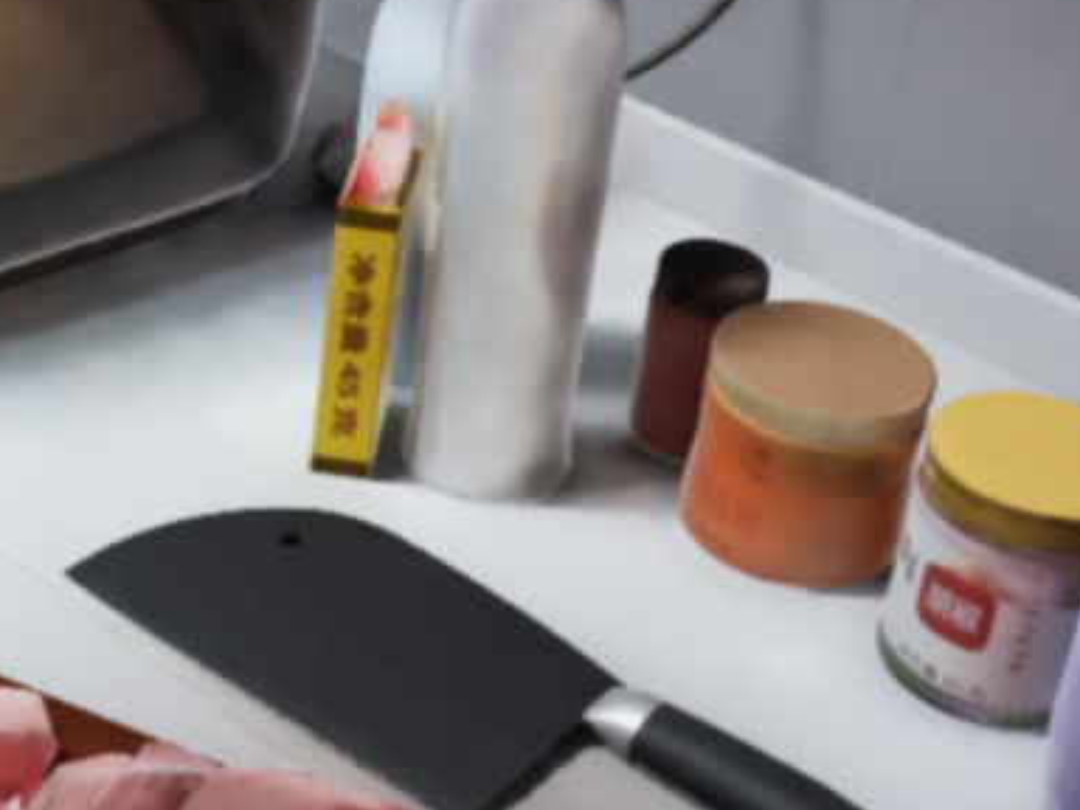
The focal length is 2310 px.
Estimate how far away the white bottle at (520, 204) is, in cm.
83.2
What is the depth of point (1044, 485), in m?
0.768
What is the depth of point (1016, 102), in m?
0.980
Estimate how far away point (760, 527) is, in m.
0.842
